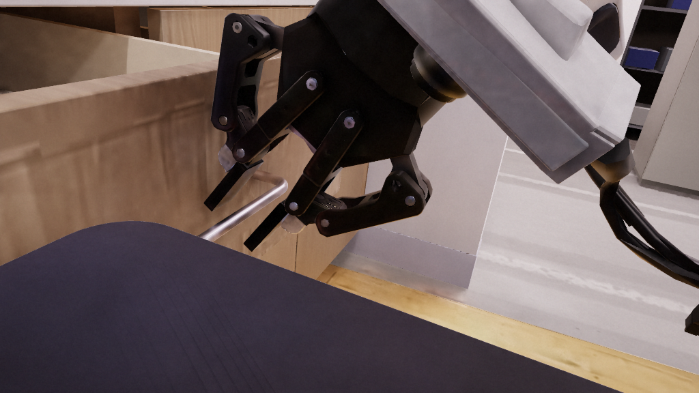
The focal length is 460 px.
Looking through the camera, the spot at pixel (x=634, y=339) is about 1362 mm away.
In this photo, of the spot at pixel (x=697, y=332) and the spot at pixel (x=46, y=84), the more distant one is the spot at pixel (x=46, y=84).
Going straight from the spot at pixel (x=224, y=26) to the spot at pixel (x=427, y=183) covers 126 mm.
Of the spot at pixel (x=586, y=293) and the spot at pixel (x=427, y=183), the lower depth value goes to the spot at pixel (x=427, y=183).
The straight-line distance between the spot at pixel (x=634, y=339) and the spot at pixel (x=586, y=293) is 221 mm.
